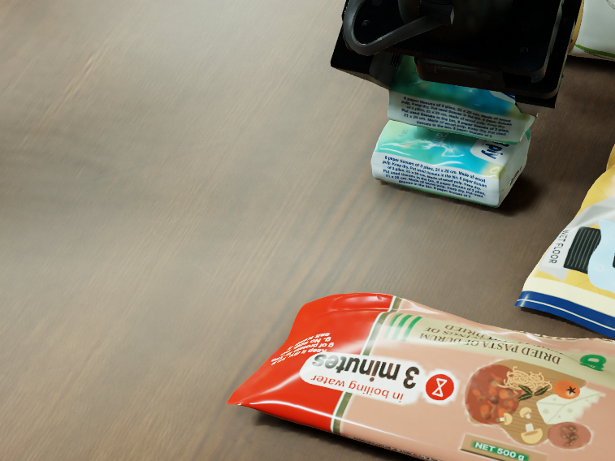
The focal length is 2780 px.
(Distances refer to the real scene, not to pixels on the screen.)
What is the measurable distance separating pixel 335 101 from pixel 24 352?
0.28 m

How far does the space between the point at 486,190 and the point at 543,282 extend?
0.07 metres

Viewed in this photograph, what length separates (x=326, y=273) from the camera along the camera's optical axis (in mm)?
1405

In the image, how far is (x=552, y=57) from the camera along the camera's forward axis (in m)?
1.37

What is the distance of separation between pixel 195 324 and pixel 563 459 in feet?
0.70

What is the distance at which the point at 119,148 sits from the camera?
1.49m

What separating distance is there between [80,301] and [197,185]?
118 mm

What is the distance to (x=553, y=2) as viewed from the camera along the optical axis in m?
1.36

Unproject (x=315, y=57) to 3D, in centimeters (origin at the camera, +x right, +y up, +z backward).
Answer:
(0.5, 9.8, -157.2)

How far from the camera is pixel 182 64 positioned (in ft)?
5.12

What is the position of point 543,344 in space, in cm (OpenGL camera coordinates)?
(10.9, -5.3, -128.8)

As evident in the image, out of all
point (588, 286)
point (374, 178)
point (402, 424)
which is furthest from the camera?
point (374, 178)

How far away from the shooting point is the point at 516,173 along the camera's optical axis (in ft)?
4.79

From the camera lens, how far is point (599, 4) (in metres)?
1.55

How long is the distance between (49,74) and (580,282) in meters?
0.34

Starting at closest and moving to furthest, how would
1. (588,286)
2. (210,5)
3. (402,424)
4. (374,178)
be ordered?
(402,424), (588,286), (374,178), (210,5)

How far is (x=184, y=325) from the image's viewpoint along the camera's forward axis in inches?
53.76

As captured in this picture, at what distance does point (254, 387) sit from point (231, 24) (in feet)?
1.16

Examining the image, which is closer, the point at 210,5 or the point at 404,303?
the point at 404,303

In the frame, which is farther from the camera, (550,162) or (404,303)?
(550,162)

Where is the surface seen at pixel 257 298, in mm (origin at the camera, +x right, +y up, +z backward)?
(-25, -34, -1386)

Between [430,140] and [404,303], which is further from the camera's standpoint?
[430,140]

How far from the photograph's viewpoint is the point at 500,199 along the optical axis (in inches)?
56.86
